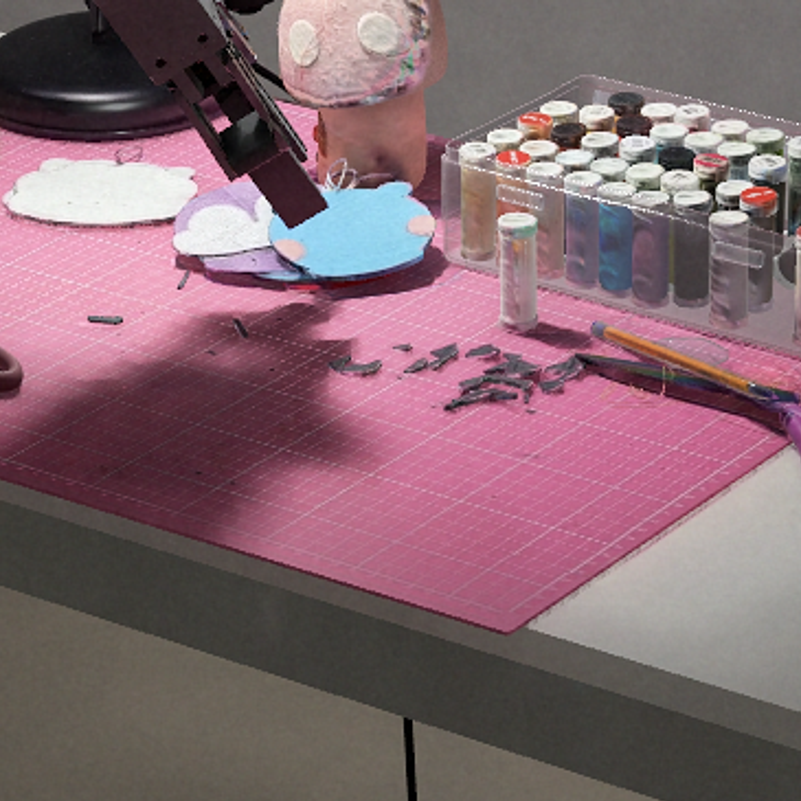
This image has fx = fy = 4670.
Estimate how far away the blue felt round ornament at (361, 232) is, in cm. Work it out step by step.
Real size ≈ 8.4 cm
Endpoints: (272, 245), (436, 222)
Size in the image = √((436 − 272)² + (245 − 222)²) = 166 px
Distance = focal length × real size / size in the image = 4670 × 8.4 / 166 = 236.3 cm
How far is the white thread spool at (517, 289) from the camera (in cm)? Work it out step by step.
Real size ≈ 5.8 cm
Endpoints: (517, 213), (517, 331)
Size in the image = 331 − 213 = 118 px
Distance = focal length × real size / size in the image = 4670 × 5.8 / 118 = 229.5 cm
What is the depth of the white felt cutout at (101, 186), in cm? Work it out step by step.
Real size ≈ 9.7 cm
Endpoints: (13, 186), (197, 186)
Size in the image = 197 − 13 = 184 px
Distance = focal length × real size / size in the image = 4670 × 9.7 / 184 = 246.2 cm
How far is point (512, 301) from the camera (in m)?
2.277
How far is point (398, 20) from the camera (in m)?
2.379
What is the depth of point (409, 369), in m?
2.242
